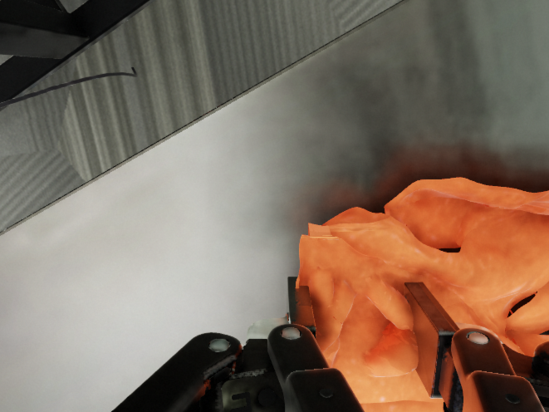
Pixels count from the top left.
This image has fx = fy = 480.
<question>What's the range from the camera to the spot at (408,242), in mm?</question>
<answer>About 160 millimetres.</answer>
<question>What distance separates the spot at (11,119) from the camera, in mm?</question>
<answer>About 1005 millimetres.</answer>
<question>Which is closer to where the photo was taken from, the spot at (188,366) or the spot at (432,80)?</question>
<answer>The spot at (188,366).</answer>
